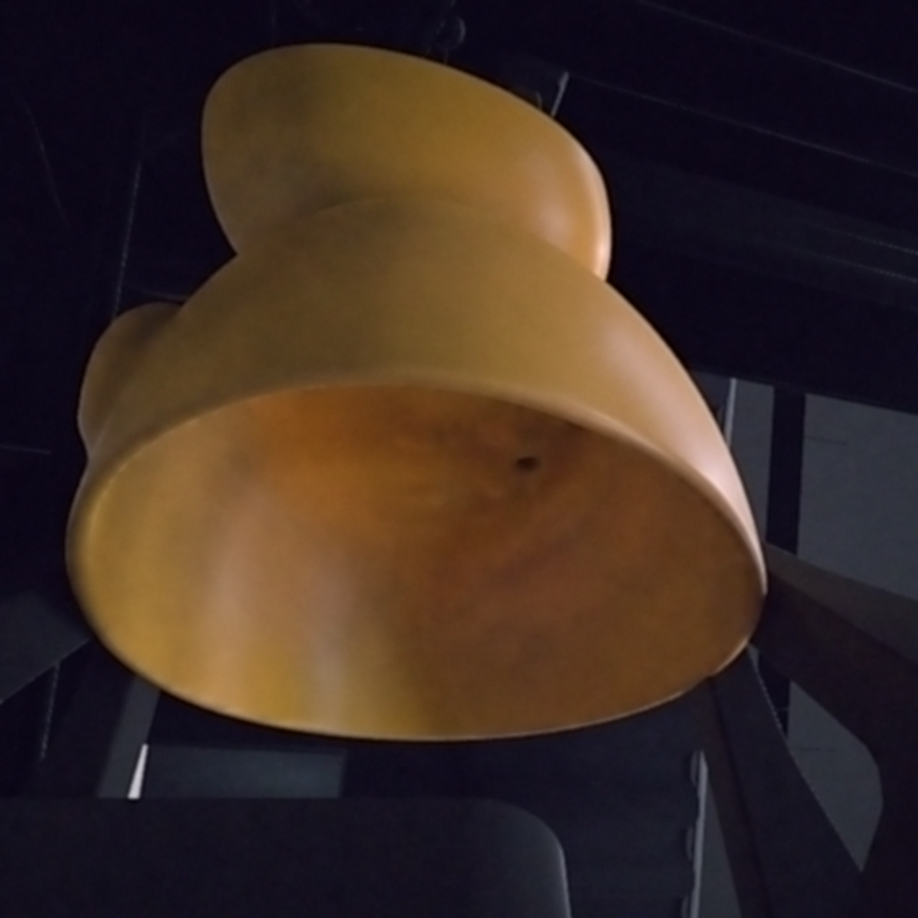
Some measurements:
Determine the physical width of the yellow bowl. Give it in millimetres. about 52 mm
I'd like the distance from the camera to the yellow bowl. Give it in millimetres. about 136 mm
